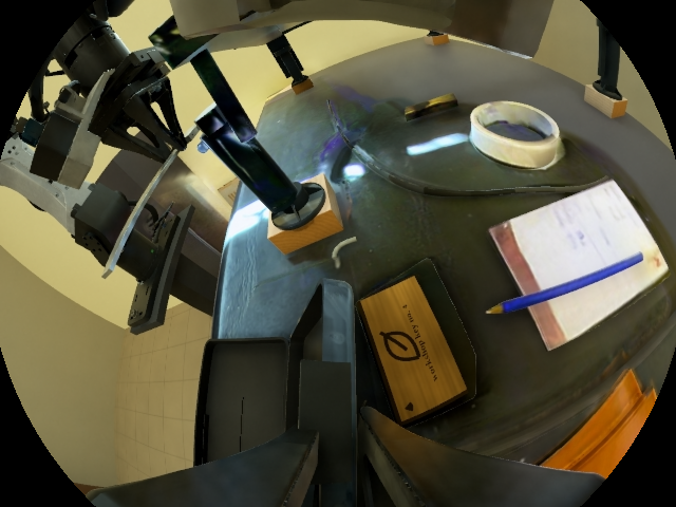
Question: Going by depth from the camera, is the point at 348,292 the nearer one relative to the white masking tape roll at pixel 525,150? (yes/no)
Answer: yes

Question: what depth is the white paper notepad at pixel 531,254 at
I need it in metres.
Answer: 0.113

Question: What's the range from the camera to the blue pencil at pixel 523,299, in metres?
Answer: 0.103

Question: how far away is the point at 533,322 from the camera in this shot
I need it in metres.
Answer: 0.101

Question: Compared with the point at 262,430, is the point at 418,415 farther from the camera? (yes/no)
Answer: no

